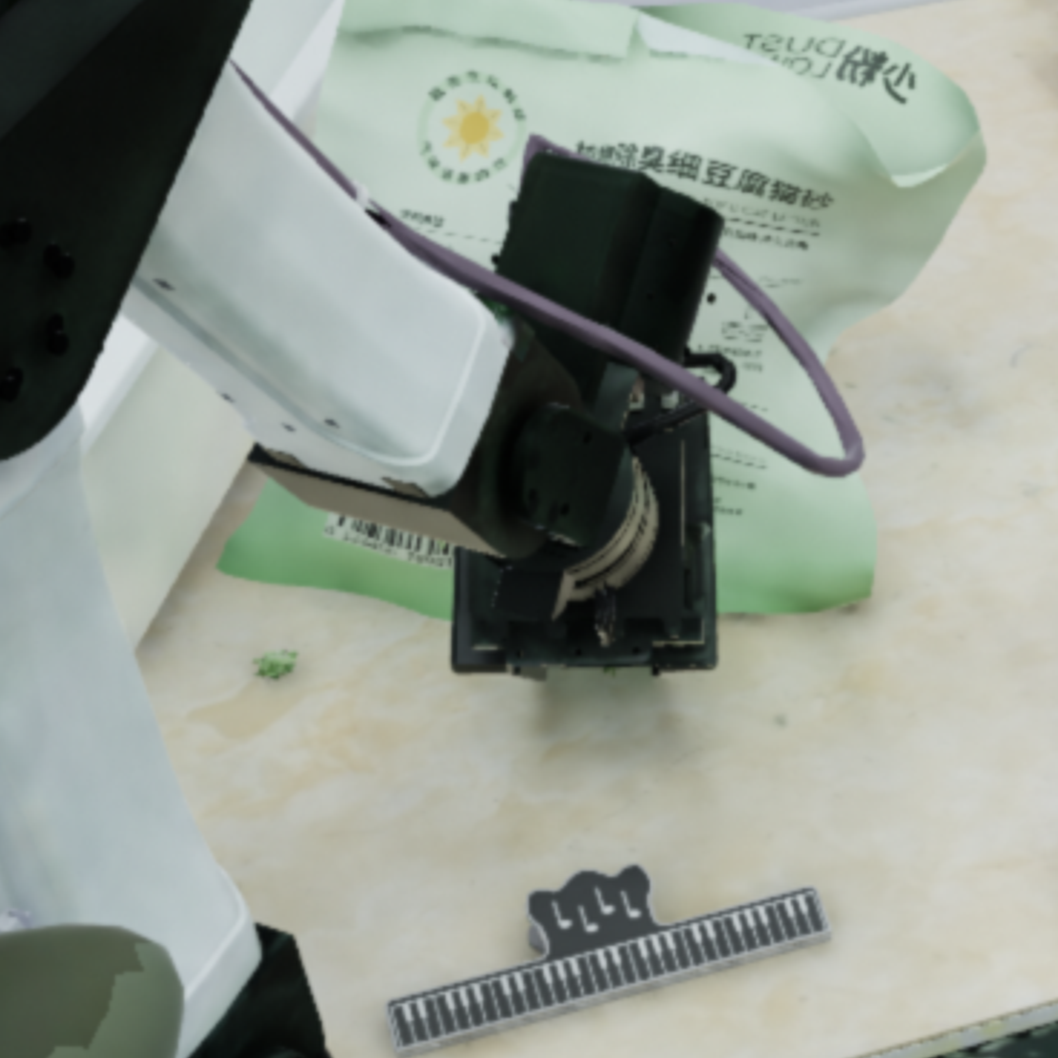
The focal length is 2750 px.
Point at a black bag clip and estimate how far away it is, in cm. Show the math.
Pixel: (576, 944)
Endpoints: (579, 871), (615, 1000)
Size in pixels = √((615 − 579)² + (1000 − 871)²) = 134 px
Real size ≈ 4.7 cm
Depth = focal length × real size / size in pixels = 2750 × 4.7 / 134 = 96.5 cm
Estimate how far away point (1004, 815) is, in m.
0.98
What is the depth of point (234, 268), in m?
0.65
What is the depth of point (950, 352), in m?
1.22
